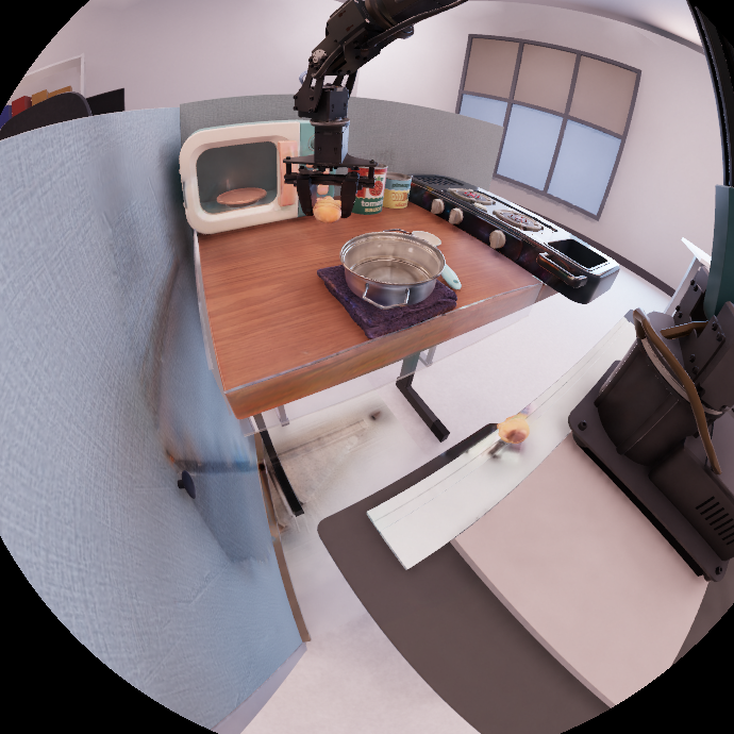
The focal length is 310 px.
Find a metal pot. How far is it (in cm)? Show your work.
Pixel: (367, 257)
Edge pixels: (345, 277), (444, 258)
Apparent span = √((444 - 345)² + (277 - 258)²) = 101 px
True span ≈ 9.6 cm
Distance from the camera = focal length · true span / apparent span = 310 · 9.6 / 101 = 29.5 cm
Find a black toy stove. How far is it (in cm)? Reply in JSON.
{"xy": [433, 194], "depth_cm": 51.3}
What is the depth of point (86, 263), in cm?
13.8
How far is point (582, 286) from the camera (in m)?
0.341
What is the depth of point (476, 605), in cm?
10.9
